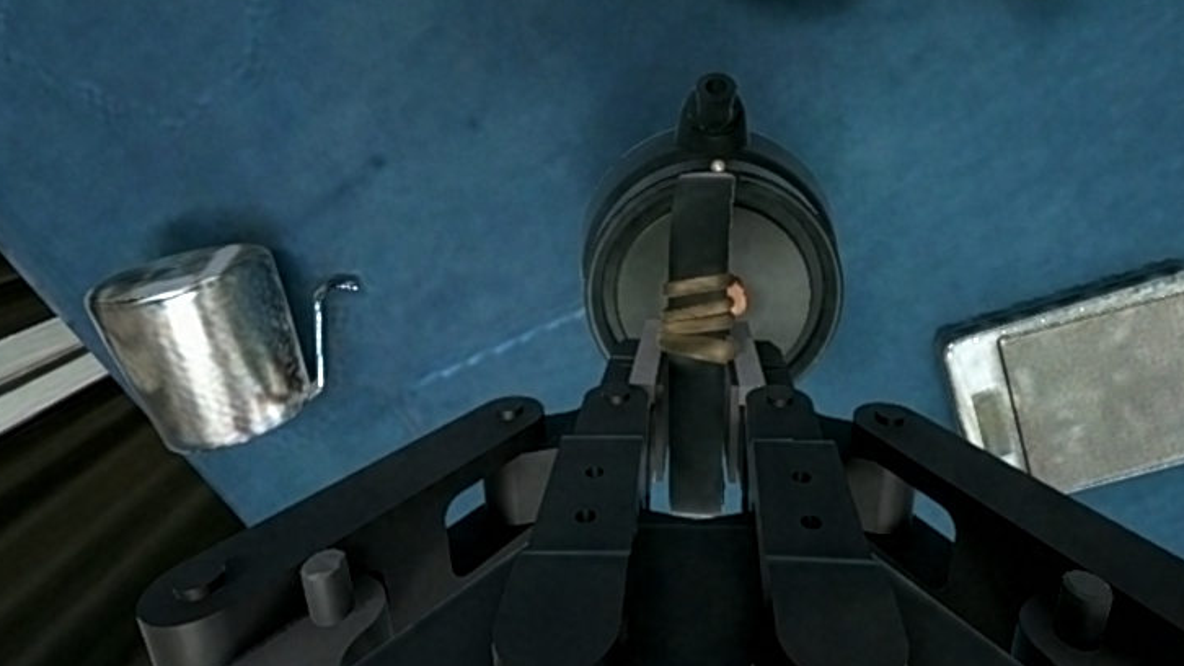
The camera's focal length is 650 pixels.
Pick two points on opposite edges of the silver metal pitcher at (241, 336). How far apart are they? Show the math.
True span ≈ 9.2 cm
Edges: (198, 250), (284, 422)
Apparent span = √((284 - 198)² + (422 - 250)²) = 192 px
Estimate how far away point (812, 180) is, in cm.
21.9
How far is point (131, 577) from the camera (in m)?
0.478
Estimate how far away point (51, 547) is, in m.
0.449
